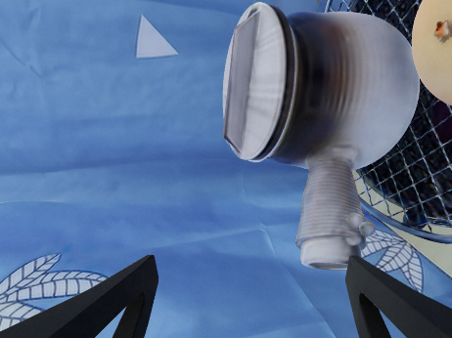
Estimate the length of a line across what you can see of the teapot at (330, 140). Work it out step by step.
Physical size ≈ 15.8 cm
Edge pixels: (300, 258), (363, 13)
Size in pixels = sqrt((363 - 300)^2 + (258 - 13)^2) = 253 px
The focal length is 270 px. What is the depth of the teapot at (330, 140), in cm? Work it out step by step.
Depth = focal length * physical size / size in pixels = 270 * 15.8 / 253 = 16.9 cm
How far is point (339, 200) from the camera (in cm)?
15.9
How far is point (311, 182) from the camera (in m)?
0.174
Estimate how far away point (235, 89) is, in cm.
17.7
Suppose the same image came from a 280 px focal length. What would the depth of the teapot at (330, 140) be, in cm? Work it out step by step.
Depth = focal length * physical size / size in pixels = 280 * 15.8 / 253 = 17.5 cm
